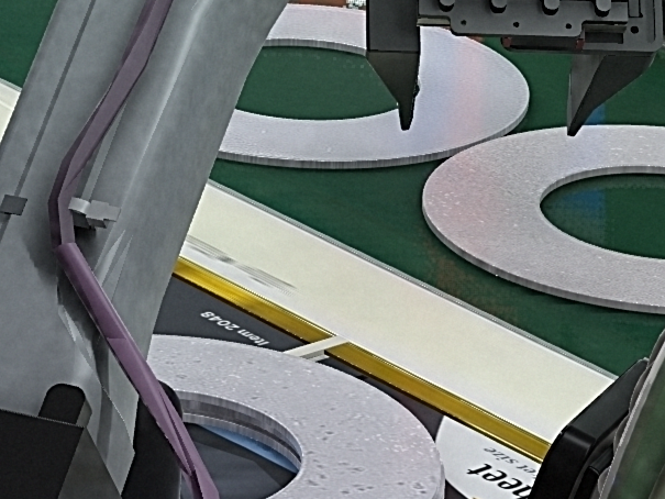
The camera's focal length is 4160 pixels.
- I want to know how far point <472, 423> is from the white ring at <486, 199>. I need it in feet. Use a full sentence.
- The white ring at <486, 199> lies at a distance from point <472, 423> of about 0.7 ft.
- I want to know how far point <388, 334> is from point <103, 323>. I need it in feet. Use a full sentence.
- Point <103, 323> lies at a distance from point <388, 334> of about 1.6 ft.
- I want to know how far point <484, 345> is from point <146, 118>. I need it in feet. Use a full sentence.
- Point <146, 118> lies at a distance from point <484, 345> of about 1.5 ft.
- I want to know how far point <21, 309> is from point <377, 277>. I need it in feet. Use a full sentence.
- Point <377, 277> lies at a distance from point <21, 309> of about 1.7 ft.
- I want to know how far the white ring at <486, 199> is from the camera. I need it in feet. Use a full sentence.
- The distance from the camera to the white ring at <486, 199> comes out to 5.6 ft.
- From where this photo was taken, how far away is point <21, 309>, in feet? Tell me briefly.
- Point <21, 309> lies at roughly 3.6 ft from the camera.
